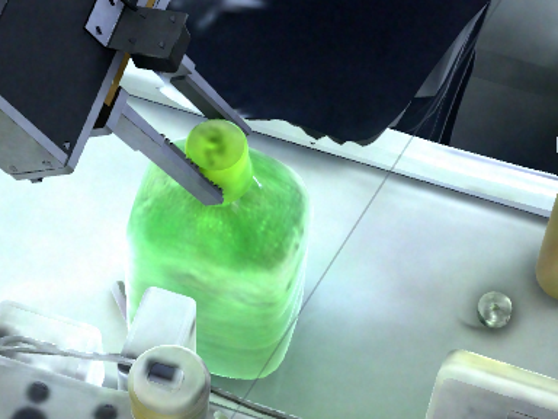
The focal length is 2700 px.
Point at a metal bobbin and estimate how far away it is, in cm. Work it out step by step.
Position in the image: (496, 303)
Endpoints: (489, 327), (498, 292)
Span in the image = √((498 − 489)² + (327 − 292)²) = 36 px
True span ≈ 2.1 cm
Depth = focal length × true span ÷ span in the image = 2700 × 2.1 ÷ 36 = 157.5 cm
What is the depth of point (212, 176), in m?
1.41
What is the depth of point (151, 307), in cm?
137.5
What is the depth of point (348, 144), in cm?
167.2
